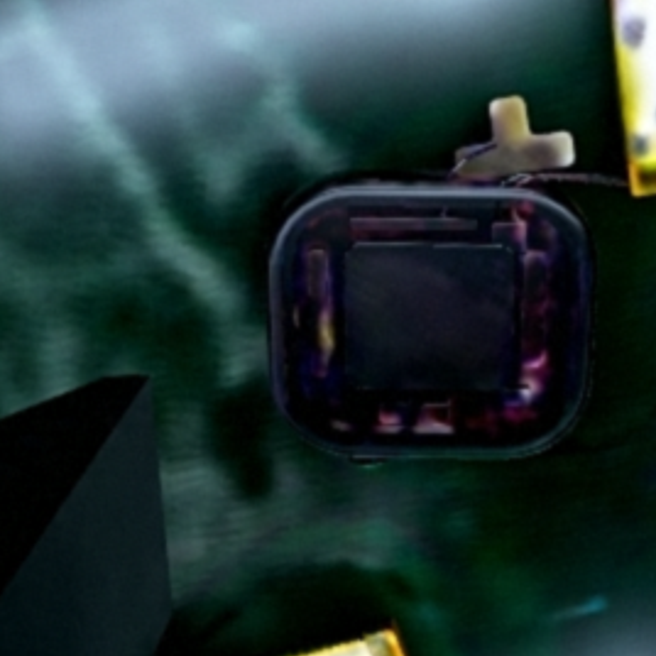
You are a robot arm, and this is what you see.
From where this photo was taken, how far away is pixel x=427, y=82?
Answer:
156 mm.
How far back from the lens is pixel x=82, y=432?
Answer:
101 mm.
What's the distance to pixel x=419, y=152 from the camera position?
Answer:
160 mm.
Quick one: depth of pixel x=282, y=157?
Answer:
162 mm.
